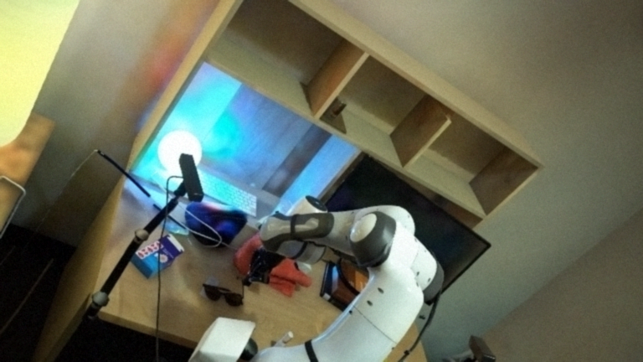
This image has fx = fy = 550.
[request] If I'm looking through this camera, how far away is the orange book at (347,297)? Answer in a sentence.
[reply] The distance between the lens and the orange book at (347,297) is 1.94 m.
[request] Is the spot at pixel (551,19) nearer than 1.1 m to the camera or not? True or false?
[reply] False
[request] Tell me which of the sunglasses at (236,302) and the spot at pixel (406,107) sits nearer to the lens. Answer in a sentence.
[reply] Weighing the sunglasses at (236,302) against the spot at pixel (406,107) for camera distance, the nearer is the sunglasses at (236,302).
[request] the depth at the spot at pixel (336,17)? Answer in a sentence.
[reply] From the lens, the spot at pixel (336,17) is about 1.65 m away.
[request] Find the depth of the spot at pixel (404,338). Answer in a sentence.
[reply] The spot at pixel (404,338) appears at a camera distance of 2.07 m.
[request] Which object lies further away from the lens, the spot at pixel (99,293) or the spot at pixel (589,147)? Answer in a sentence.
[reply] Of the pair the spot at pixel (99,293) and the spot at pixel (589,147), the one farther out is the spot at pixel (589,147).
